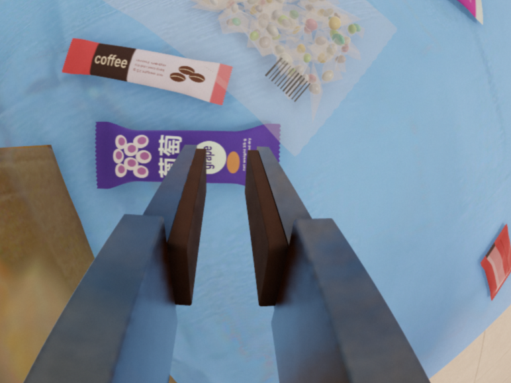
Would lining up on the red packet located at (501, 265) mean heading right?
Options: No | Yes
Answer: Yes
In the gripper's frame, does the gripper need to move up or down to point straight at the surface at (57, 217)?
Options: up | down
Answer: down
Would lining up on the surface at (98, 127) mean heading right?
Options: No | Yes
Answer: No
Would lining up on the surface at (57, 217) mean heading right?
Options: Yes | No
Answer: No
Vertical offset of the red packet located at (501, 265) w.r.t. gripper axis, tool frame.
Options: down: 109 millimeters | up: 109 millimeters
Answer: down: 109 millimeters
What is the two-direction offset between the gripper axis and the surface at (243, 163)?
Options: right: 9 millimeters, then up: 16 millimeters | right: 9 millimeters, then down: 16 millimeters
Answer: right: 9 millimeters, then down: 16 millimeters
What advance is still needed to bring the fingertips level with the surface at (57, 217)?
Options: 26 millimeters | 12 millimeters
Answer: 26 millimeters
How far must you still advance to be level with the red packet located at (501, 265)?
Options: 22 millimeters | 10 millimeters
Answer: 22 millimeters
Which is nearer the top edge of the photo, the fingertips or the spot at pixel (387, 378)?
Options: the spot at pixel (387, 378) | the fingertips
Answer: the fingertips
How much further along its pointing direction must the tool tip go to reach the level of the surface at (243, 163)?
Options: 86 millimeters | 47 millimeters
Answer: 47 millimeters
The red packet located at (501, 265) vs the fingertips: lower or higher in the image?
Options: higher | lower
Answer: lower
